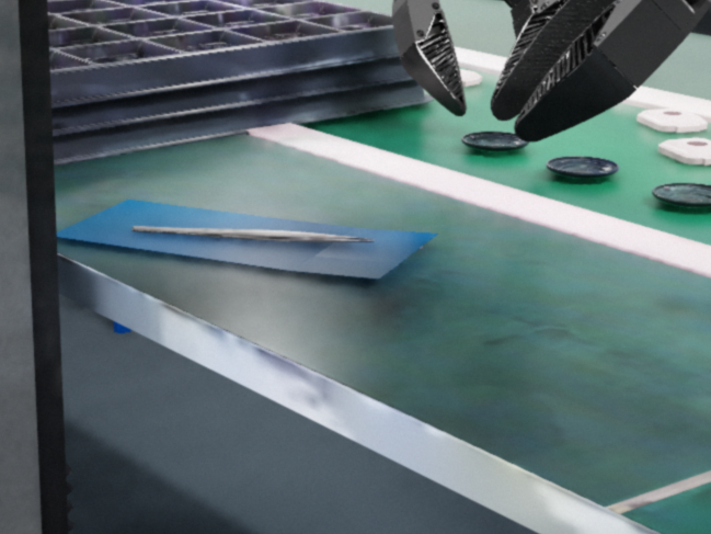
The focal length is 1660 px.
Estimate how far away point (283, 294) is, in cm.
80.3
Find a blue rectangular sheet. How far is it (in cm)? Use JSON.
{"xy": [394, 242], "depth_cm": 86.9}
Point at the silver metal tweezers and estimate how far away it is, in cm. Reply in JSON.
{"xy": [293, 237], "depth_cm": 87.8}
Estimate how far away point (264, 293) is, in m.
0.804
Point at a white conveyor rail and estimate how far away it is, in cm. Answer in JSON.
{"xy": [538, 207], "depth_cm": 94.9}
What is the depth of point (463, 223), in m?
0.925
